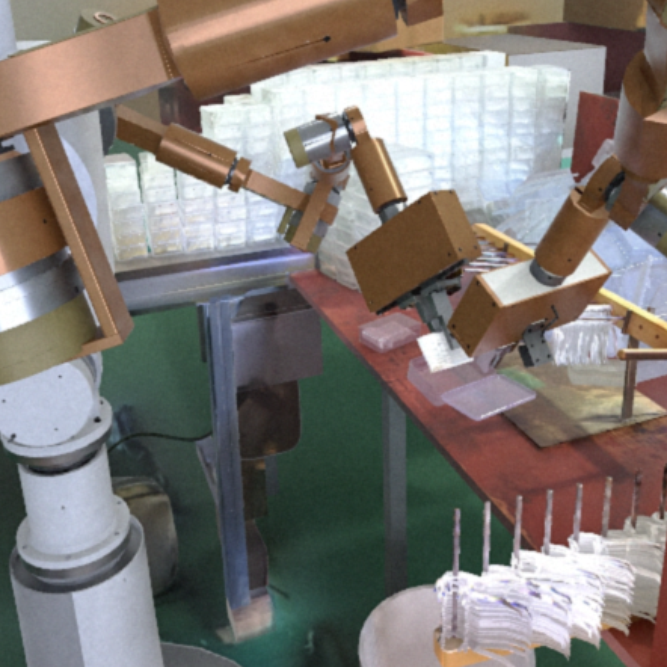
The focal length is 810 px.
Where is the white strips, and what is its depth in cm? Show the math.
Position in the image: (483, 613)
Edges: (440, 614), (532, 626)
Span in pixels = √((532 − 440)² + (626 − 614)²) = 93 px
Actual span ≈ 7.5 cm
Distance = focal length × actual span / span in pixels = 810 × 7.5 / 93 = 65.3 cm
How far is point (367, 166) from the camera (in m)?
0.954
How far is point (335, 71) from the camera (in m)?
1.812
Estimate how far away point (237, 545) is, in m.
1.770
